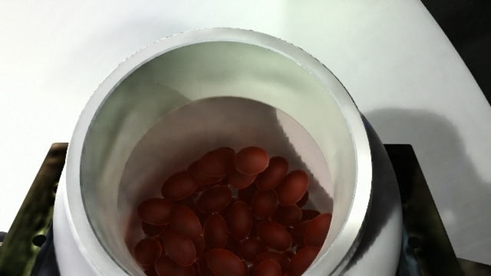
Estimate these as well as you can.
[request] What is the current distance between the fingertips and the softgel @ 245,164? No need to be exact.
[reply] 1 cm
